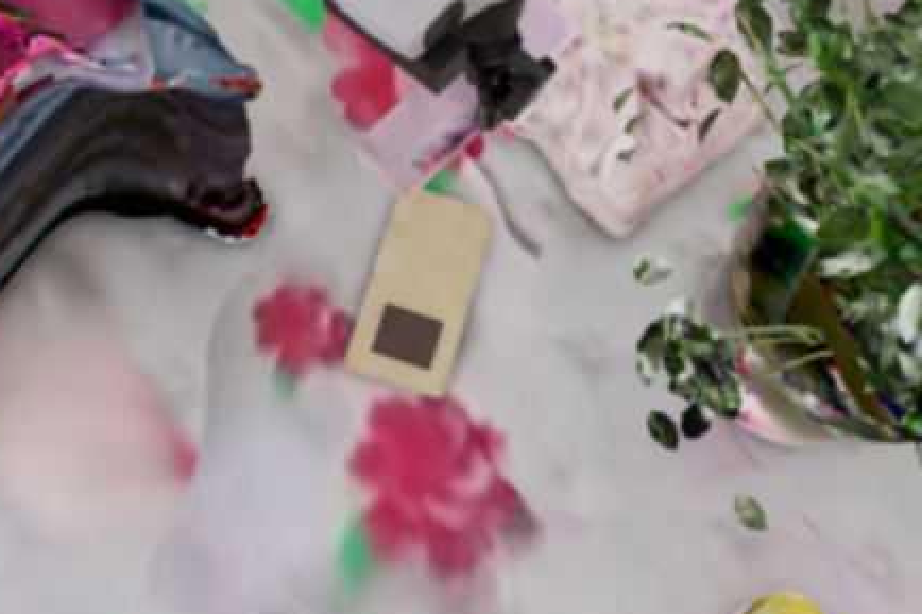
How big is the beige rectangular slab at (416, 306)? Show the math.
Actual size ~ 15.5 cm
Opposite edges: (391, 384), (452, 197)
Size in the image = sqrt((452 - 391)**2 + (384 - 197)**2) = 197 px
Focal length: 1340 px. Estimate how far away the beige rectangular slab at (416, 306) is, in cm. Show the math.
Depth = focal length * actual size / size in the image = 1340 * 15.5 / 197 = 105.4 cm
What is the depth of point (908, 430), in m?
0.808
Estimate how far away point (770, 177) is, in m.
0.883
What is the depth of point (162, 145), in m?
0.929
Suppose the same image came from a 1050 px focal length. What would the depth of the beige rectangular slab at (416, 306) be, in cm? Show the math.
Depth = focal length * actual size / size in the image = 1050 * 15.5 / 197 = 82.6 cm
